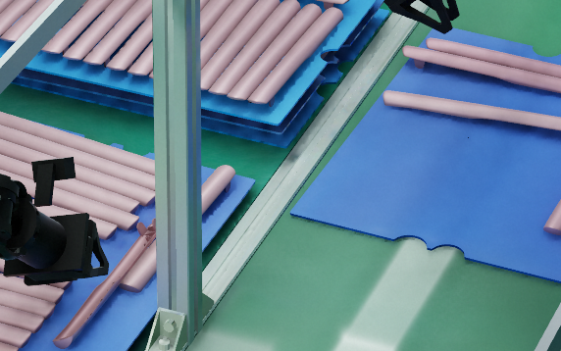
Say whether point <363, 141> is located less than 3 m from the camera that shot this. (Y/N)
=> N.
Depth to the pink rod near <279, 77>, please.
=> About 3.75 m.
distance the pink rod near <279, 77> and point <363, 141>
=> About 0.13 m.
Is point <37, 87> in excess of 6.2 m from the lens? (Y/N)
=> N.
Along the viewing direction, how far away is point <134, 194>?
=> About 3.61 m.
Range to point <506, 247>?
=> About 3.59 m.
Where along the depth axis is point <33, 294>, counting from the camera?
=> About 3.43 m.
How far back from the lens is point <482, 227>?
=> About 3.62 m.
